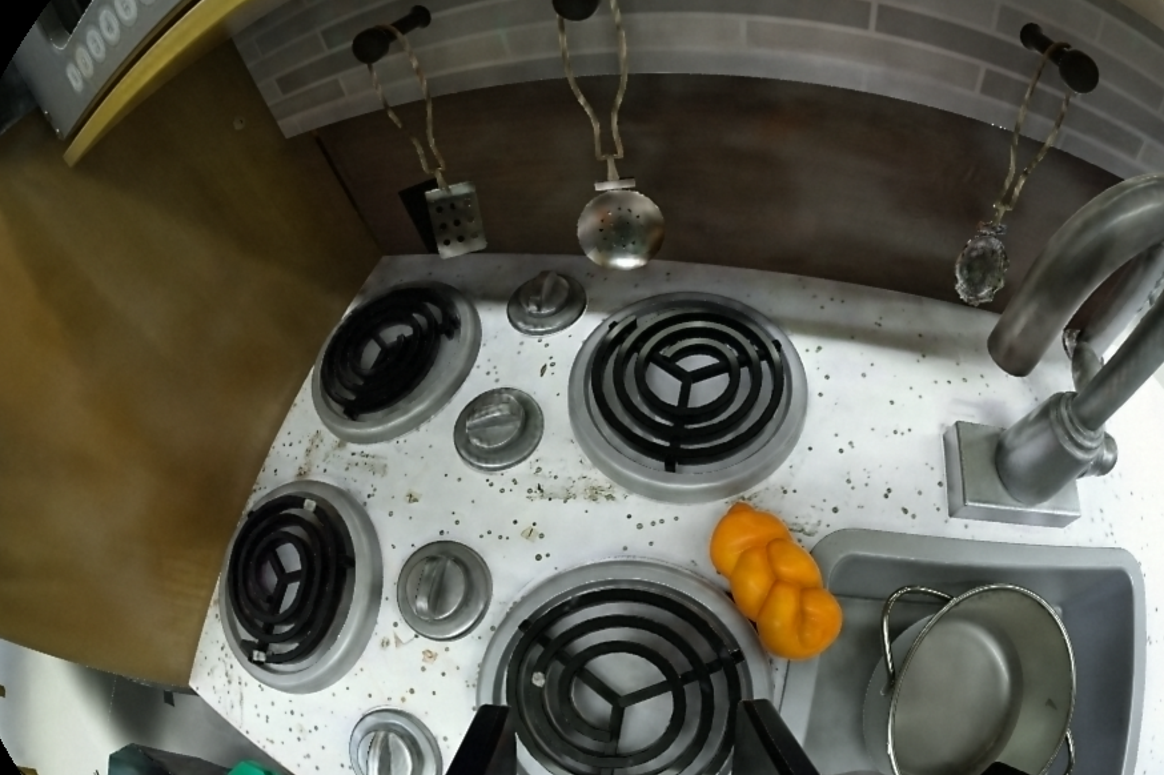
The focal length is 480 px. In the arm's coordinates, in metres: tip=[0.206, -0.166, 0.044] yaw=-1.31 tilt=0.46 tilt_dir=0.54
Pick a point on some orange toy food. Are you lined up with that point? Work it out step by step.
Orange toy food: at (763, 574)
Where the gripper would land: (651, 701)
Error right in the picture ~ 0.050 m
Error up in the picture ~ 0.052 m
Picture right, in the arm's axes = (cos(yaw), sin(yaw)) = (cos(-1.31), sin(-1.31)) = (0.258, -0.966)
Picture up, in the arm's axes = (-sin(yaw), cos(yaw)) = (0.966, 0.258)
Move = error right * picture right + error up * picture up = 0.050 * (0.258, -0.966) + 0.052 * (0.966, 0.258) = (0.063, -0.035) m
New position = tip + move = (0.206, -0.166) + (0.063, -0.035) = (0.269, -0.201) m
Length of the move = sqrt(0.063**2 + (-0.035)**2) = 0.072 m
Lined up (within 0.02 m)? 0.072 >= 0.02, so no
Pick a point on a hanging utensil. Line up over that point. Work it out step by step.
Hanging utensil: at (594, 213)
Where the gripper would land: (651, 701)
Error right in the picture ~ -0.015 m
Error up in the picture ~ 0.216 m
Picture right, in the arm's axes = (cos(yaw), sin(yaw)) = (cos(-1.31), sin(-1.31)) = (0.258, -0.966)
Picture up, in the arm's axes = (-sin(yaw), cos(yaw)) = (0.966, 0.258)
Move = error right * picture right + error up * picture up = -0.015 * (0.258, -0.966) + 0.216 * (0.966, 0.258) = (0.205, 0.070) m
New position = tip + move = (0.206, -0.166) + (0.205, 0.070) = (0.411, -0.096) m
Length of the move = sqrt(0.205**2 + 0.070**2) = 0.217 m
Lined up before the move (within 0.02 m)? 0.217 >= 0.02, so no
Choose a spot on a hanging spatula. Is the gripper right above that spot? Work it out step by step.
Hanging spatula: at (454, 248)
Where the gripper would land: (651, 701)
Error right in the picture ~ -0.099 m
Error up in the picture ~ 0.226 m
Picture right, in the arm's axes = (cos(yaw), sin(yaw)) = (cos(-1.31), sin(-1.31)) = (0.258, -0.966)
Picture up, in the arm's axes = (-sin(yaw), cos(yaw)) = (0.966, 0.258)
Move = error right * picture right + error up * picture up = -0.099 * (0.258, -0.966) + 0.226 * (0.966, 0.258) = (0.193, 0.154) m
New position = tip + move = (0.206, -0.166) + (0.193, 0.154) = (0.399, -0.012) m
Length of the move = sqrt(0.193**2 + 0.154**2) = 0.247 m
Lined up (within 0.02 m)? 0.247 >= 0.02, so no
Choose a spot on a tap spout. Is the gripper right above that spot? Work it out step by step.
Tap spout: at (1023, 340)
Where the gripper would land: (651, 701)
Error right in the picture ~ 0.120 m
Error up in the picture ~ 0.086 m
Picture right, in the arm's axes = (cos(yaw), sin(yaw)) = (cos(-1.31), sin(-1.31)) = (0.258, -0.966)
Picture up, in the arm's axes = (-sin(yaw), cos(yaw)) = (0.966, 0.258)
Move = error right * picture right + error up * picture up = 0.120 * (0.258, -0.966) + 0.086 * (0.966, 0.258) = (0.114, -0.094) m
New position = tip + move = (0.206, -0.166) + (0.114, -0.094) = (0.320, -0.260) m
Length of the move = sqrt(0.114**2 + (-0.094)**2) = 0.148 m
Lined up (within 0.02 m)? 0.148 >= 0.02, so no
